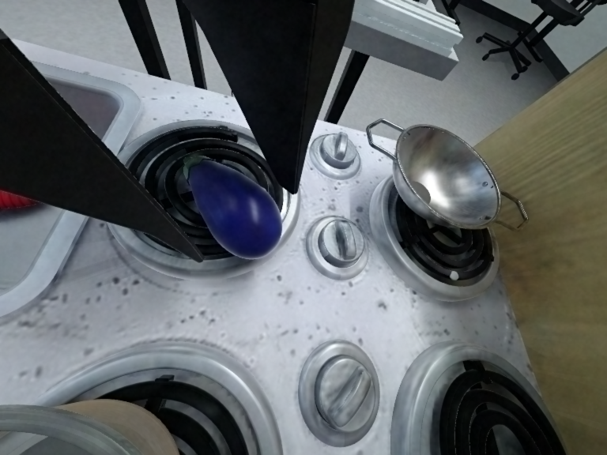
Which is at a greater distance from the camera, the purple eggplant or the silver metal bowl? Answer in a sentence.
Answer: Of the purple eggplant and the silver metal bowl, the one with the larger depth is the silver metal bowl.
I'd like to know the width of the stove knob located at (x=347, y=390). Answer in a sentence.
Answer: From the image, the width of the stove knob located at (x=347, y=390) is estimated at 3.7 cm.
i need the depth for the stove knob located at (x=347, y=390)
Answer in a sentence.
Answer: The scene depth at the stove knob located at (x=347, y=390) is 11.5 cm.
